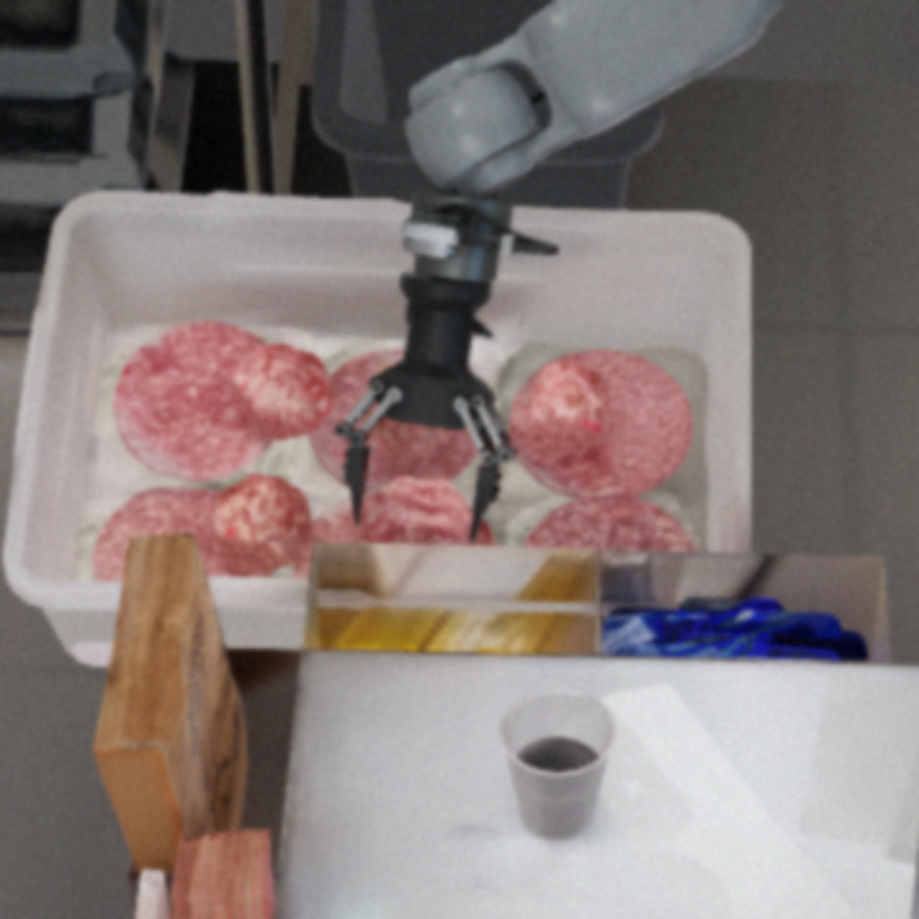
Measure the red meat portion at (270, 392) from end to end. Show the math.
True size: about 7.8 cm
Edge pixels: (229, 392), (331, 392)
Size in the image = 331 - 229 = 102 px
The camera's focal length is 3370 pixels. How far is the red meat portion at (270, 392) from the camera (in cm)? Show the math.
Depth = focal length * true size / size in the image = 3370 * 7.8 / 102 = 257.7 cm
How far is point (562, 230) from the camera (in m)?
2.667
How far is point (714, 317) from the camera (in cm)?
270.6
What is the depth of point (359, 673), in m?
2.297
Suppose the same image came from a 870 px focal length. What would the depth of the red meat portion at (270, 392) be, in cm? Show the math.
Depth = focal length * true size / size in the image = 870 * 7.8 / 102 = 66.5 cm
